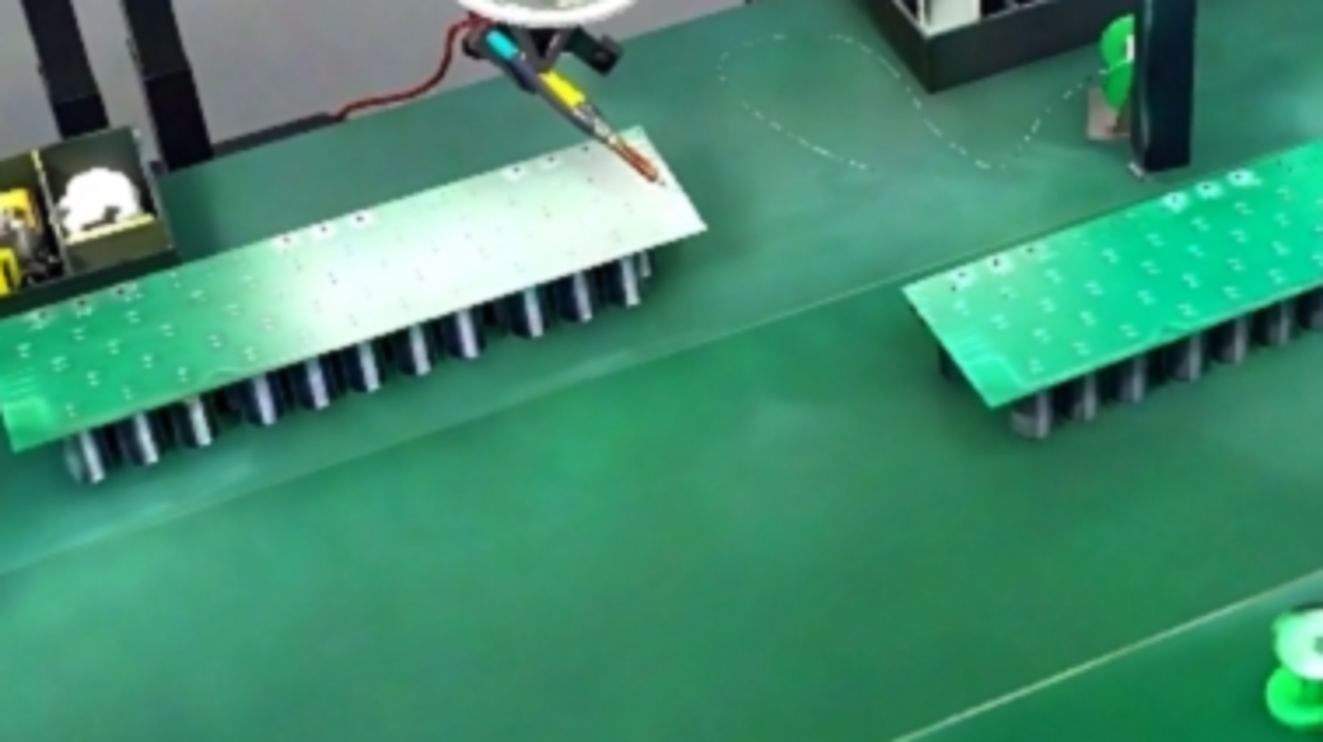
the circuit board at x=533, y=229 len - 1.9 feet
